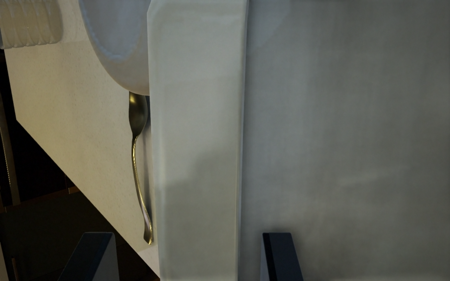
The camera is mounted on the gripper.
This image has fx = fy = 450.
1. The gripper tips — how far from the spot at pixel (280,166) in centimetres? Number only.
3.3
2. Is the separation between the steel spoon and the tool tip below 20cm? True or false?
False
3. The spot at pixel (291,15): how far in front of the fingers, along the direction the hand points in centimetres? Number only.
0.7
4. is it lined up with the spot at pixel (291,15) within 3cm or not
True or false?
False
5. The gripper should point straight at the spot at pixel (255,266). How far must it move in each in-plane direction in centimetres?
1.7 to the right, 0.9 down
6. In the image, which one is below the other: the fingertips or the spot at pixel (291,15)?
The fingertips
